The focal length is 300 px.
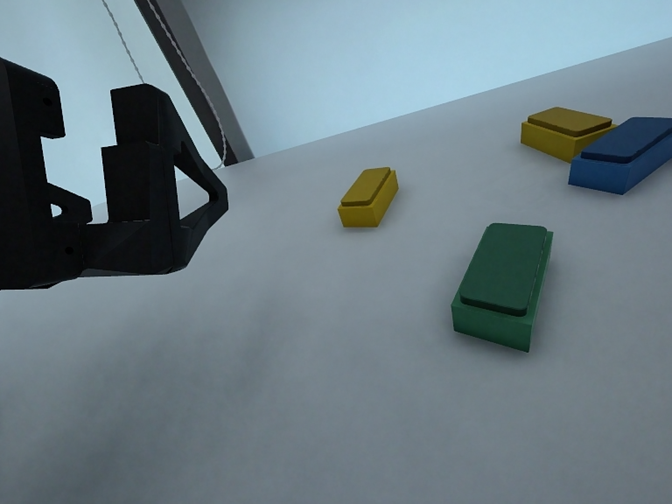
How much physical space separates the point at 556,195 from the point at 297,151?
0.377 meters

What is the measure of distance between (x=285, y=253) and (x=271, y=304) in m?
0.058

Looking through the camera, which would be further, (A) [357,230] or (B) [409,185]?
(B) [409,185]

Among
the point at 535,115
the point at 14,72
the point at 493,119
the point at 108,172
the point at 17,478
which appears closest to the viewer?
the point at 14,72

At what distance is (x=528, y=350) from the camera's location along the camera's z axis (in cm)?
12.8

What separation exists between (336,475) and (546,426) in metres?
0.079

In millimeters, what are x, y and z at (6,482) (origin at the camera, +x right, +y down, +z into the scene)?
(-173, 121, 157)

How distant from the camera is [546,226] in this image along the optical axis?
0.184 m

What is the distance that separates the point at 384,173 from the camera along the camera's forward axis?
260mm

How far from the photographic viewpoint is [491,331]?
0.435ft

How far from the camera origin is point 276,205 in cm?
34.0

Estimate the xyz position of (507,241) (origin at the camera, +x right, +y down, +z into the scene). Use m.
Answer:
(0.087, -0.005, 0.150)

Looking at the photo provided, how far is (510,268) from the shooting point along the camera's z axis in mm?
137

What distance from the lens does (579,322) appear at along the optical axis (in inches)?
5.19

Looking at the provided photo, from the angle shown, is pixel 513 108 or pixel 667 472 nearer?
pixel 667 472

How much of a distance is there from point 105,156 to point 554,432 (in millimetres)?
184

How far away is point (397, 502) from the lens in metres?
0.102
